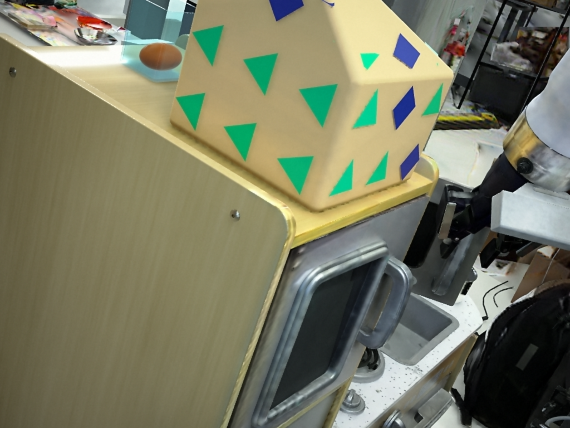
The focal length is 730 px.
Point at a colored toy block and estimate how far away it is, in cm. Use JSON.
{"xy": [242, 71], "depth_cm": 61.5}
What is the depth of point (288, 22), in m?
0.579
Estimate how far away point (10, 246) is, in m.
0.750
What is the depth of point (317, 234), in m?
0.588
